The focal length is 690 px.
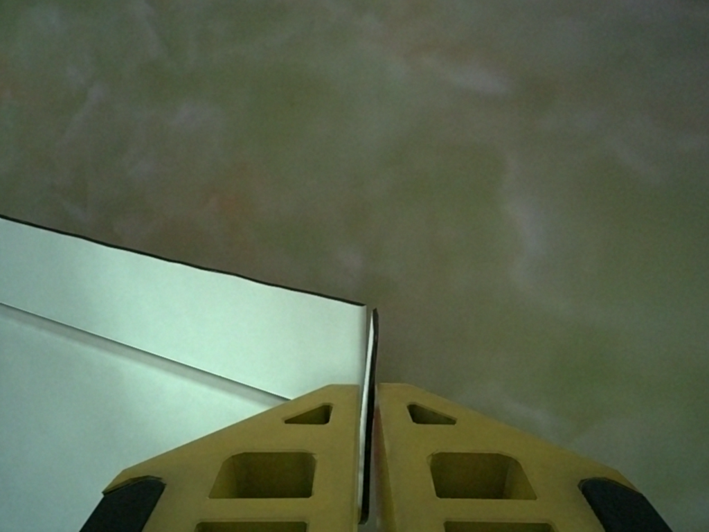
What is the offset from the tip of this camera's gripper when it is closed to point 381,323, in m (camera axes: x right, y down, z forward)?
(0.007, -0.001, 0.116)

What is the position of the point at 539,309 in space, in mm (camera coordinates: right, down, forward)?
(55, 13, 206)

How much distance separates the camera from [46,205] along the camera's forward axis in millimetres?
265

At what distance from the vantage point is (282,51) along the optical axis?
0.237 m

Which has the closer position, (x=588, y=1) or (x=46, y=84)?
(x=588, y=1)

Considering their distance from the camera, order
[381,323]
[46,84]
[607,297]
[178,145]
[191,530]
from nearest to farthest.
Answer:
[191,530] → [607,297] → [381,323] → [178,145] → [46,84]

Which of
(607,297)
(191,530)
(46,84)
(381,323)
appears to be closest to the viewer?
(191,530)

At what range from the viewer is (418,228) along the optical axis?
21.9 centimetres

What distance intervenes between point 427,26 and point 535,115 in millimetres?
46

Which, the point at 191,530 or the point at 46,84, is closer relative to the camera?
the point at 191,530

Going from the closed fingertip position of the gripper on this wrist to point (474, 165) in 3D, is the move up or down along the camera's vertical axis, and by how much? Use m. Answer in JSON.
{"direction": "up", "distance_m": 0.051}

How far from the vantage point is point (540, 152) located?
0.684 ft

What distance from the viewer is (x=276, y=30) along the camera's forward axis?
0.239 m

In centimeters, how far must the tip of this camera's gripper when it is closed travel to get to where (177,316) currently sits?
3.8

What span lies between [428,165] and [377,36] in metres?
0.047

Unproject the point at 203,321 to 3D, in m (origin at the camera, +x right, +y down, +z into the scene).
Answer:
(-0.026, 0.010, 0.118)

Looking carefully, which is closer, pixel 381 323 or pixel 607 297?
pixel 607 297

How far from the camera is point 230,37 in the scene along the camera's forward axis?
0.244m

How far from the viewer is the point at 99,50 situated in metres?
0.262

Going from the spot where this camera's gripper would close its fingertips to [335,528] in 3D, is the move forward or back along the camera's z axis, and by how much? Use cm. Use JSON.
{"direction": "back", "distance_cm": 4.1}

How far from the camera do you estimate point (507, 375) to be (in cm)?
20.8

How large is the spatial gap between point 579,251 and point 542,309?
0.066 ft

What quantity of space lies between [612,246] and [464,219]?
0.044 m

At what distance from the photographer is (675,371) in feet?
0.635

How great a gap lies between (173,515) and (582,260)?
16.3 cm

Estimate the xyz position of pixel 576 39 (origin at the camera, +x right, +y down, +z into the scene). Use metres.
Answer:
(0.067, -0.068, 0.207)

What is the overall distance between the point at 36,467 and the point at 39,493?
0.40 inches
